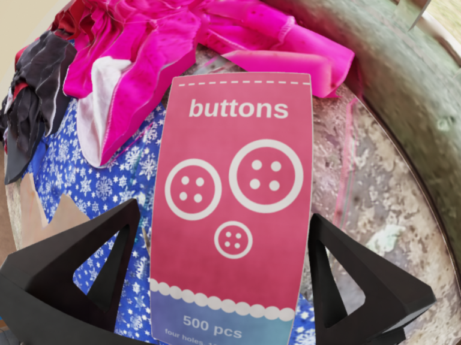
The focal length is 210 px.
The lateral move that lines the hand up with the black garment near (x=28, y=114) is 0.350 meters to the left.
To line up with point (x=100, y=141), the gripper must shift left.
Lining my fingers up with point (x=168, y=100) takes a sideways move of 0.038 meters to the left.
Distance from the claw tips to point (x=225, y=32) is estimated at 0.179 meters.
Along where the gripper points, the separation between its tips and the black garment near (x=28, y=114) is 0.160 meters.
